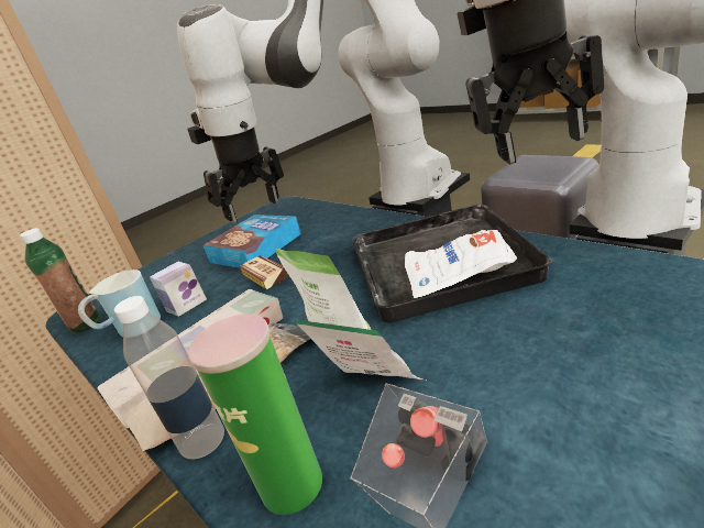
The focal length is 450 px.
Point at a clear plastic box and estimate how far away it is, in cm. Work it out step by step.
Pixel: (402, 451)
Opposite edges: (397, 516), (441, 399)
Apparent span = sqrt((441 - 397)**2 + (516 - 399)**2) = 125 px
Physical span ~ 11.3 cm
Distance = focal length * physical span / apparent span = 450 * 11.3 / 125 = 40.7 cm
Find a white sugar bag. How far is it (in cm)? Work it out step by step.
Pixel: (424, 282)
Opposite edges: (408, 276), (506, 243)
Apparent span = sqrt((506 - 408)**2 + (276 - 243)**2) = 103 px
Physical span ~ 17.4 cm
Distance = focal length * physical span / apparent span = 450 * 17.4 / 103 = 76.0 cm
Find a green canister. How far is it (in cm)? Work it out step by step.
Pixel: (277, 454)
Opposite edges: (235, 447), (300, 415)
Apparent span = sqrt((300 - 235)**2 + (447 - 415)**2) = 72 px
Physical span ~ 6.6 cm
Distance = focal length * physical span / apparent span = 450 * 6.6 / 72 = 41.2 cm
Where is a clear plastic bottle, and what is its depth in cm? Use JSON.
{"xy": [189, 417], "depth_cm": 51.9}
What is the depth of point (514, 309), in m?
0.668
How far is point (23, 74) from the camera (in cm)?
106.2
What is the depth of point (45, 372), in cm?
117.4
